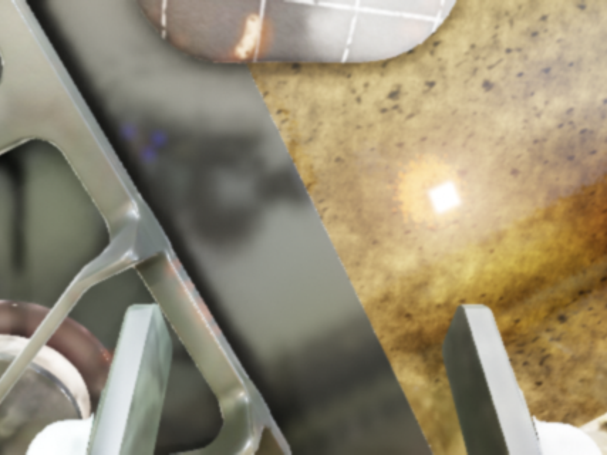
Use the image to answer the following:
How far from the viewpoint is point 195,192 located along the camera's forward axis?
23.5 centimetres

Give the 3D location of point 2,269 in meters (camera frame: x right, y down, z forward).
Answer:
(-0.140, 0.020, 0.230)

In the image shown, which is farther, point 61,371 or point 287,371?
point 287,371

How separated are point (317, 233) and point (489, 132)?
0.099m

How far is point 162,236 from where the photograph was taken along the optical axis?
0.703 feet

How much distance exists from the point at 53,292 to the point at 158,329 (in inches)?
5.82

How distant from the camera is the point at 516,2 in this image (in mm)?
237

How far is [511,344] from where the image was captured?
0.294 m

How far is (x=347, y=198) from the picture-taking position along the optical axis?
25.1 cm

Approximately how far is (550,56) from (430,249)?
11.0 cm

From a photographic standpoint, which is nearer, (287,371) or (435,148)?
(435,148)

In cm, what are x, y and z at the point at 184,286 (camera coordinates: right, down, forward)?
(-5.3, 2.6, 22.1)

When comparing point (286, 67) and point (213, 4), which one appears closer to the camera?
point (213, 4)

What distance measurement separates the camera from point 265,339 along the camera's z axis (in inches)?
10.37

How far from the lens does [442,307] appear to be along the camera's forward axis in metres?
0.279

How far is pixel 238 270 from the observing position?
250 mm

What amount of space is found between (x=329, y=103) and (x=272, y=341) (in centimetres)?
12.5
